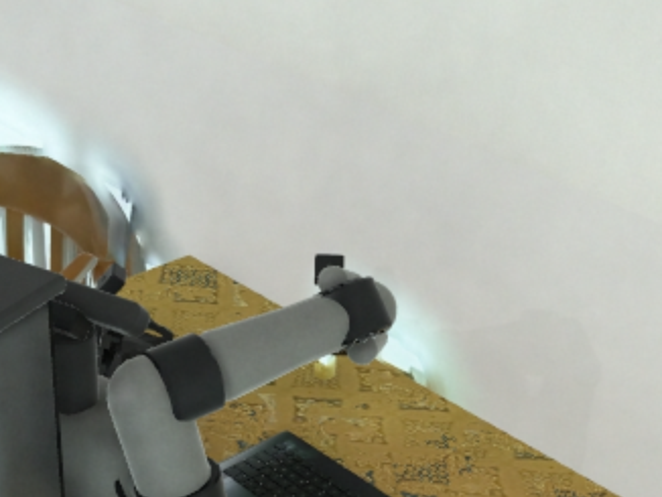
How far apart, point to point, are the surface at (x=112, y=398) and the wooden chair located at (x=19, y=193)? 1.30 m
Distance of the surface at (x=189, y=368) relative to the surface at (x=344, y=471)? 0.53 m
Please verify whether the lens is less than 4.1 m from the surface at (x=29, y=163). yes
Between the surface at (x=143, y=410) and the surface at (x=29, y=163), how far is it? 1.26 m
